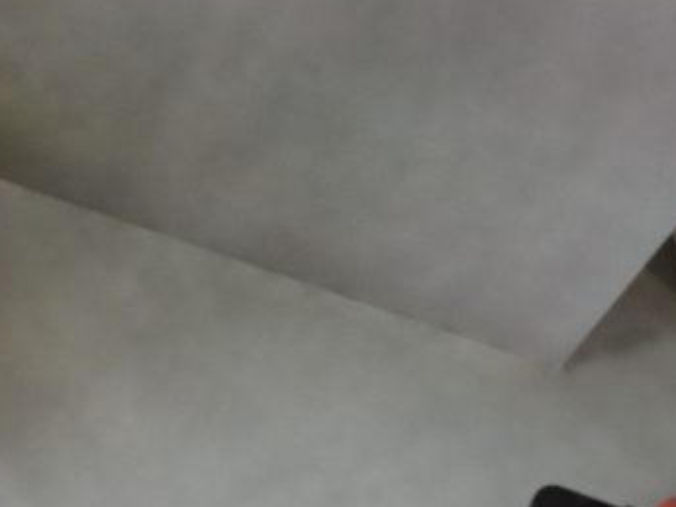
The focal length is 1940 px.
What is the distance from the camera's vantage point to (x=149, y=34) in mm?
669

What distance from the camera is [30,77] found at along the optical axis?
0.713 meters

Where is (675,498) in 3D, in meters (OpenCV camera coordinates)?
(0.129, 0.094, 0.769)

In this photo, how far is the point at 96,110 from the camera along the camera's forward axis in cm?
72.1

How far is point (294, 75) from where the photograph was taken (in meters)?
0.668

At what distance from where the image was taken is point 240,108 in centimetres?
69.5

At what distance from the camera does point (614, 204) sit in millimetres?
688

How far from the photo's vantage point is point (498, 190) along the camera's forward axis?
0.699 meters

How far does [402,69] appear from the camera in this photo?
2.130 feet

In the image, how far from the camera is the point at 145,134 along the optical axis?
2.384ft
